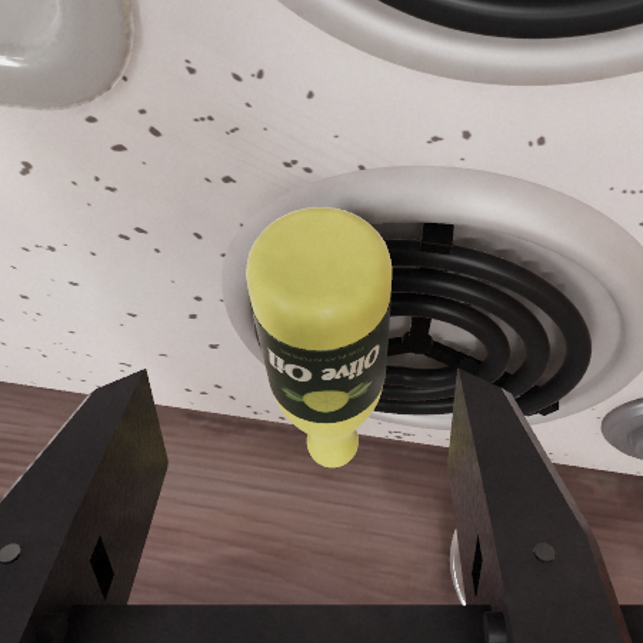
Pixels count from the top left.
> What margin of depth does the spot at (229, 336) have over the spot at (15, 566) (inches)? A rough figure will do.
6
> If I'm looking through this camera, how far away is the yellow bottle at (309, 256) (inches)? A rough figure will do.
5
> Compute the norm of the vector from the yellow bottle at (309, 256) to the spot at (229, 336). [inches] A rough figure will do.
4
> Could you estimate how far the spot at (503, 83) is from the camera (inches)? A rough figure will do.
5
